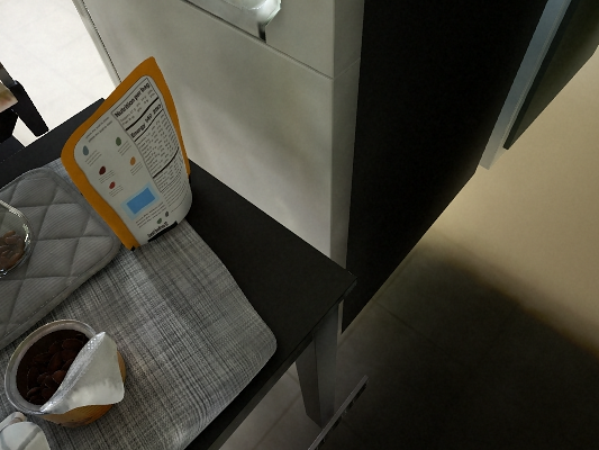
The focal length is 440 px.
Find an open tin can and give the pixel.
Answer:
(91, 369)

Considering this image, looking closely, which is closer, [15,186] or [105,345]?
[105,345]

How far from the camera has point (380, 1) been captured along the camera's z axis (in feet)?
1.48

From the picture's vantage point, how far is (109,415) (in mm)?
430

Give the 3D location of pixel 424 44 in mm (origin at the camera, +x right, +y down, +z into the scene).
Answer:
(167, -241, 594)

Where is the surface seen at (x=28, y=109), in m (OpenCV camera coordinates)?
(-0.517, -0.220, 0.845)

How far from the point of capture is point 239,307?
19.07 inches

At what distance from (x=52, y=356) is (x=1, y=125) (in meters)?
0.54

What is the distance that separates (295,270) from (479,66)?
60.6 cm

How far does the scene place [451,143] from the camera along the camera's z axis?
100.7 centimetres

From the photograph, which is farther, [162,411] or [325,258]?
[325,258]

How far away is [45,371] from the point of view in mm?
420

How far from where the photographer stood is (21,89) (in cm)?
81.4

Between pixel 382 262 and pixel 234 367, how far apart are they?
0.73 m

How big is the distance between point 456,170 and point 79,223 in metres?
0.99

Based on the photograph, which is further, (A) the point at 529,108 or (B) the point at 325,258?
(A) the point at 529,108

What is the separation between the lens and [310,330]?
0.47m

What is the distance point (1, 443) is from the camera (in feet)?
1.15
